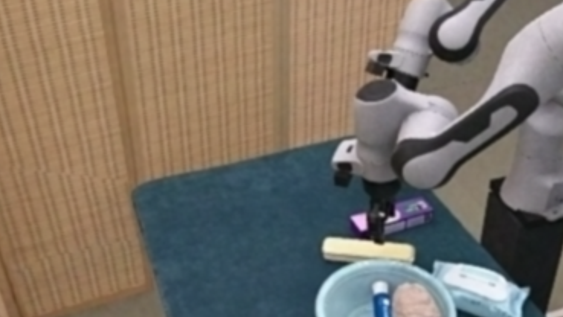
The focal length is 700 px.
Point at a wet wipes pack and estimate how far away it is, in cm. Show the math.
Position in the image: (473, 293)
Opposite edges: (471, 312), (485, 269)
Size in the image = sqrt((485 - 471)^2 + (312 - 269)^2) = 45 px
Actual size: about 9.3 cm
Distance = focal length * actual size / size in the image = 700 * 9.3 / 45 = 144.7 cm
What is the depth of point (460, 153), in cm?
108.7
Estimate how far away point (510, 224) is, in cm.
166.6
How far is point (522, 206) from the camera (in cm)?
163.5
